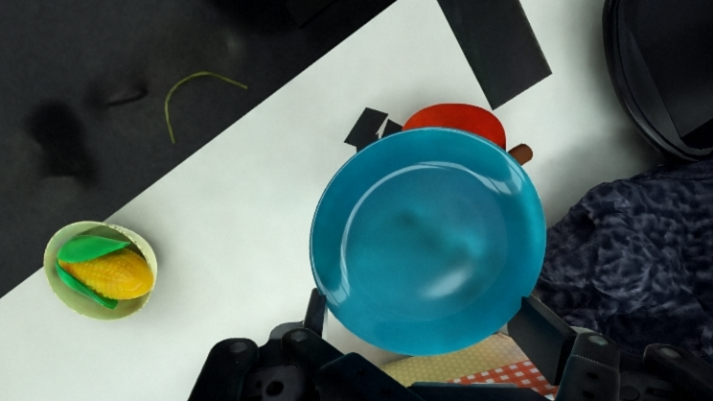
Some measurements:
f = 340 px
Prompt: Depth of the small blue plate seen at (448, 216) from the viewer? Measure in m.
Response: 0.147 m.

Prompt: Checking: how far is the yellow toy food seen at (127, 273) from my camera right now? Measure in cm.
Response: 23.8 cm.

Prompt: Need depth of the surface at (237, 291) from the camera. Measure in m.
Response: 0.296 m.

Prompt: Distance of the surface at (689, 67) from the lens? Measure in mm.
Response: 271 mm.

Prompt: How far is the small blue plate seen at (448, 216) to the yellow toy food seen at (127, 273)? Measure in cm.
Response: 22.8 cm.

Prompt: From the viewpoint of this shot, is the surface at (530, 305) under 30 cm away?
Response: Yes.

